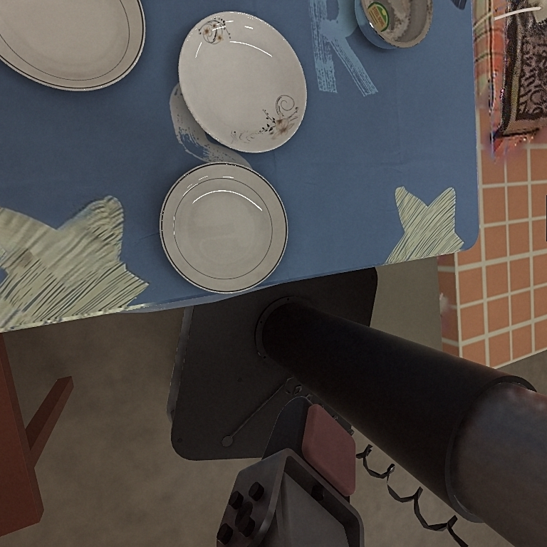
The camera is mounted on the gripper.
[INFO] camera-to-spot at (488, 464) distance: 31 centimeters
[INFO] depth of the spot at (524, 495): 28 centimeters
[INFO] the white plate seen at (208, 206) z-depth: 44 centimeters
